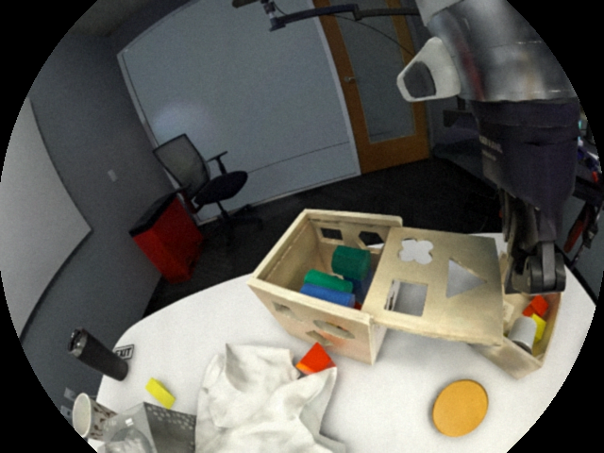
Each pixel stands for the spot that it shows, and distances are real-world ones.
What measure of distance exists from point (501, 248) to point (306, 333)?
38.9 cm

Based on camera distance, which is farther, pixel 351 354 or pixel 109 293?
pixel 109 293

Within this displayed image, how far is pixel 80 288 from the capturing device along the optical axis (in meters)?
0.79

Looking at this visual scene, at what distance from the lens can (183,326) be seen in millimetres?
364

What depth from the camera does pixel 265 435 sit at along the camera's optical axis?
14.5cm

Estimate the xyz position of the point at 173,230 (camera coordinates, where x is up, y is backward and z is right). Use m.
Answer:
(-0.036, -1.574, -1.107)

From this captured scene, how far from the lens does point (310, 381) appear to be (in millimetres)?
193

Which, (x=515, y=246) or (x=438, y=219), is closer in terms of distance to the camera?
(x=515, y=246)

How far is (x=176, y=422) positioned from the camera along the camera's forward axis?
140 millimetres

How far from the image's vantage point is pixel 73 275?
75.6 centimetres

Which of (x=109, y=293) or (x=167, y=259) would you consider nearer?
(x=109, y=293)

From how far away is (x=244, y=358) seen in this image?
239mm

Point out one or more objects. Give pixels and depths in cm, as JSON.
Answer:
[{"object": "chair", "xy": [207, 194], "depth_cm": 159.3}, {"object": "red box", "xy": [179, 240], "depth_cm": 163.2}, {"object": "dark green block", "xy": [345, 257], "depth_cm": 25.0}, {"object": "dark tumbler", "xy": [101, 355], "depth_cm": 22.8}]

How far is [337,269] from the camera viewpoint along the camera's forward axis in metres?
0.26

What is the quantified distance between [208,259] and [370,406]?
6.097 ft

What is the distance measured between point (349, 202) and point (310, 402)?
1748 mm

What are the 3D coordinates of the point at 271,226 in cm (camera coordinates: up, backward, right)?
(-0.4, -188.0, -27.6)

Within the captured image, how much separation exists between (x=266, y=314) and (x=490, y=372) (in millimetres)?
367
